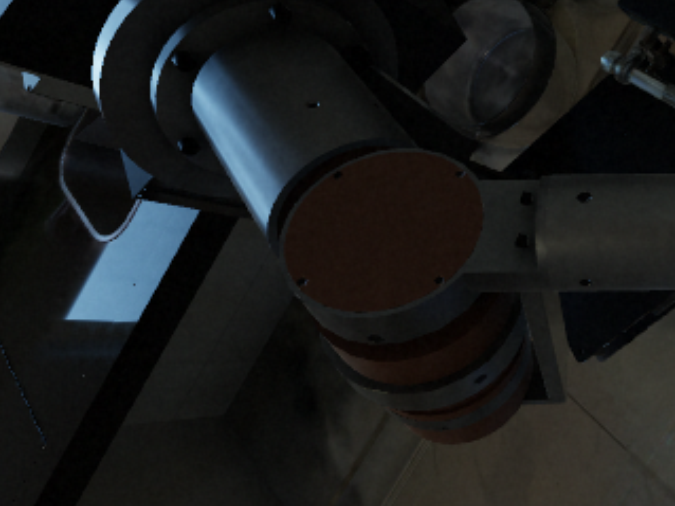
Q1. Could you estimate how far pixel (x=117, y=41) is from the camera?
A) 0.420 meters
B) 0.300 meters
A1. A)

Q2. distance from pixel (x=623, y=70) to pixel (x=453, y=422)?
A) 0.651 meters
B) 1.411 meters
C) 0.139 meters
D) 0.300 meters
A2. A)

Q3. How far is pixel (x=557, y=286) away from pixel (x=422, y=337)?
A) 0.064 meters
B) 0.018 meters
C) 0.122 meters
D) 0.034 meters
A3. A)

